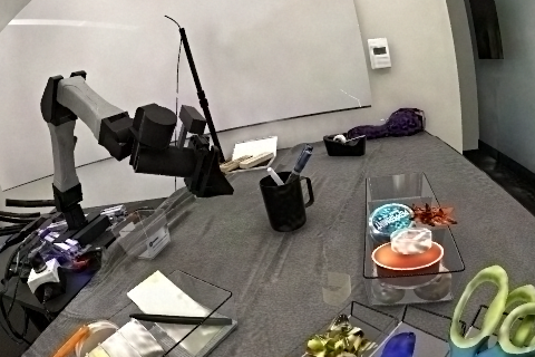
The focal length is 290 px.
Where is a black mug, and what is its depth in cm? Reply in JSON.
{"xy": [280, 202], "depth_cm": 55.5}
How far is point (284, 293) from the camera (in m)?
0.417
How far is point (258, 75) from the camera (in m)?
1.167
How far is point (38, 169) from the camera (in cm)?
161.7
